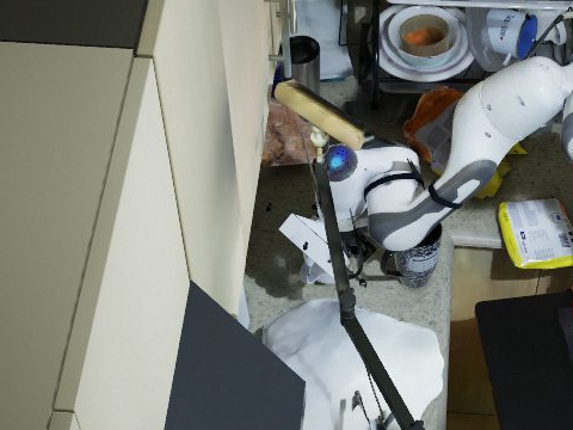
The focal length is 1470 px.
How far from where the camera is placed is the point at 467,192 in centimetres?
231.0

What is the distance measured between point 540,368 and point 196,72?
1317 millimetres

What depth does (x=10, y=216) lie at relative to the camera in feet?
4.04

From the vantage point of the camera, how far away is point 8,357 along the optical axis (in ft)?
3.78

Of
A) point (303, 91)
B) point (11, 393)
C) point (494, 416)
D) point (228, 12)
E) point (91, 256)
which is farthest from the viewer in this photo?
point (494, 416)

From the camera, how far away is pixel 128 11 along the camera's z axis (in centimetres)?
136.3

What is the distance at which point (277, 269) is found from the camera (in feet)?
9.24

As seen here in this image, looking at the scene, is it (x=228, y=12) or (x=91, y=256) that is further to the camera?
(x=228, y=12)

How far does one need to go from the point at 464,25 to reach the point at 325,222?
3.184 feet

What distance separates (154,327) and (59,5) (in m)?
0.32

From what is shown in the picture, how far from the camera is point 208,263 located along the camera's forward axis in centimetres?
175.3

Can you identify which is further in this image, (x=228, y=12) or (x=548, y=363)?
(x=548, y=363)

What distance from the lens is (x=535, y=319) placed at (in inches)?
108.02

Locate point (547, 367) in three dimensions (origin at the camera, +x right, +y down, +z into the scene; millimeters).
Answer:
(477, 279, 2683)

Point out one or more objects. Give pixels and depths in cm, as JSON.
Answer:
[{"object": "yellow white packet", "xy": [522, 223], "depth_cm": 282.0}]

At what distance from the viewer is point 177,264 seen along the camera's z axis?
1541 mm

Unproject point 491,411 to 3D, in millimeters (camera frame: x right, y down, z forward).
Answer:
(480, 460, 3439)

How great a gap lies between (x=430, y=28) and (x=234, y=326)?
150.7 centimetres
